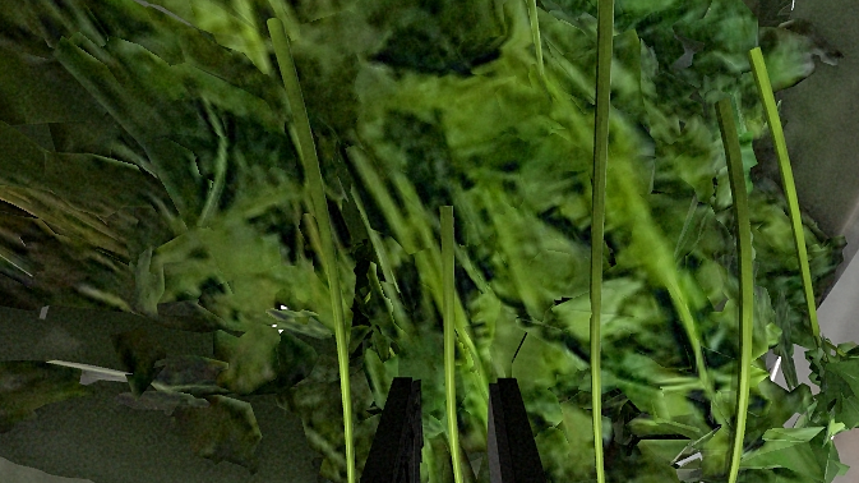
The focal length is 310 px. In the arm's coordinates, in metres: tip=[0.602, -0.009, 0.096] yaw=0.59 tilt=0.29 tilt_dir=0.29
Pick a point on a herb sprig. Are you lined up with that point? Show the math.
Herb sprig: at (734, 161)
Where the gripper would land: (448, 392)
Offset right in the image ≈ 0.092 m
Offset up in the image ≈ 0.085 m
Image right, in the arm's axes = (cos(yaw), sin(yaw)) = (cos(0.59), sin(0.59)) = (0.831, 0.556)
Image up, in the arm's axes = (-sin(yaw), cos(yaw)) = (-0.556, 0.831)
Move = offset right × image right + offset up × image up = 0.092 × (0.831, 0.556) + 0.085 × (-0.556, 0.831) = (0.029, 0.122) m
Target = tip + move = (0.602, -0.009) + (0.029, 0.122) = (0.631, 0.113) m
Distance to move = √(0.029² + 0.122²) = 0.125 m
Lined up (within 0.02 m)? 0.125 ≥ 0.02, so no
